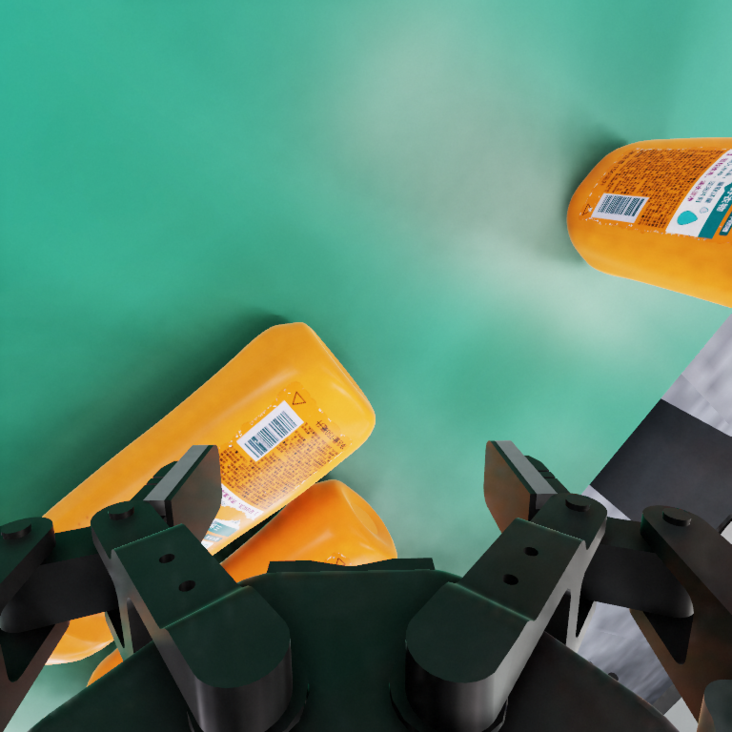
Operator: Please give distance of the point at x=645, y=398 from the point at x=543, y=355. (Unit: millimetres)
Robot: Roughly 155 millimetres
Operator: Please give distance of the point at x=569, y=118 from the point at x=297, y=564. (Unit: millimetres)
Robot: Roughly 321 millimetres
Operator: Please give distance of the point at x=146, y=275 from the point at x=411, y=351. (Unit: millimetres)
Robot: Roughly 177 millimetres
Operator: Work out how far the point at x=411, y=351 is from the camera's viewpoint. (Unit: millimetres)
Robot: Roughly 328 millimetres
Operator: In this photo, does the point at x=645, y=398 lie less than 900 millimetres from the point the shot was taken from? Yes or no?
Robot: Yes
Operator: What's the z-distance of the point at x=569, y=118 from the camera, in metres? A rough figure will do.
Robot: Roughly 0.29 metres
